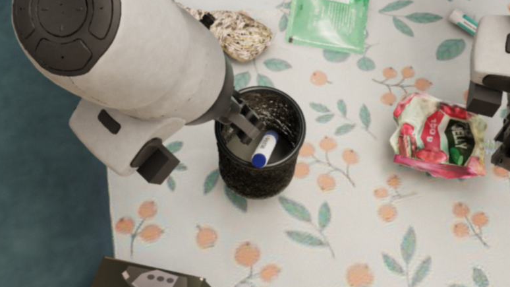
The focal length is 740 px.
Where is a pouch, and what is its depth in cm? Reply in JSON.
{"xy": [416, 117], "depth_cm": 82.2}
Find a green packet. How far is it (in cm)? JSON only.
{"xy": [337, 18], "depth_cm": 94.8}
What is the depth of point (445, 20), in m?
0.967
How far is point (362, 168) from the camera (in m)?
0.867
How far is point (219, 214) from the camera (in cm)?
83.3
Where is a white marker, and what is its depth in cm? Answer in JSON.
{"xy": [265, 148], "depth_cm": 71.0}
